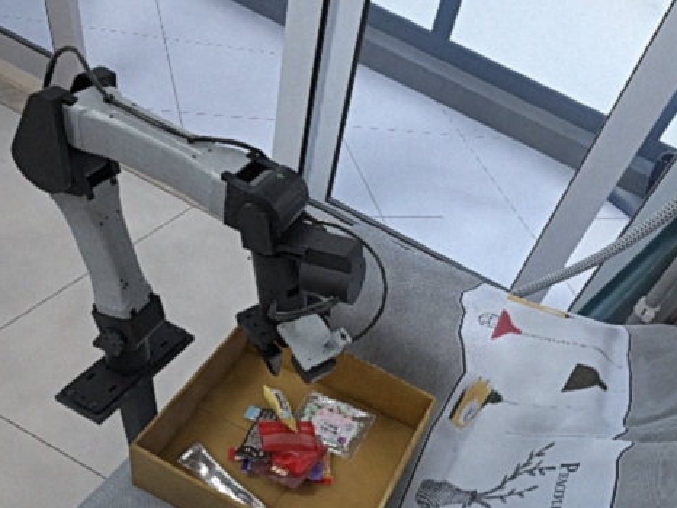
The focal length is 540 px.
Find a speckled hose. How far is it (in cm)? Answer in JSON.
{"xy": [587, 263], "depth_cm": 112.2}
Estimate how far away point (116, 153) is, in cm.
56.5
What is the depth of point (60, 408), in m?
1.144
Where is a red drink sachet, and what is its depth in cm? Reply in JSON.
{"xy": [282, 470], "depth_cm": 74.7}
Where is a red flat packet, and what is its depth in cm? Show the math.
Position in the image: (281, 437)
Edge pixels: (260, 436), (314, 436)
Size in pixels = 314 - 260 = 54 px
Real size ≈ 8.0 cm
Depth = focal length · real size / size in pixels = 540 · 8.0 / 54 = 80.0 cm
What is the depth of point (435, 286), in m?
0.912
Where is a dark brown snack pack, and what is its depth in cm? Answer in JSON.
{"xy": [254, 452], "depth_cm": 75.7}
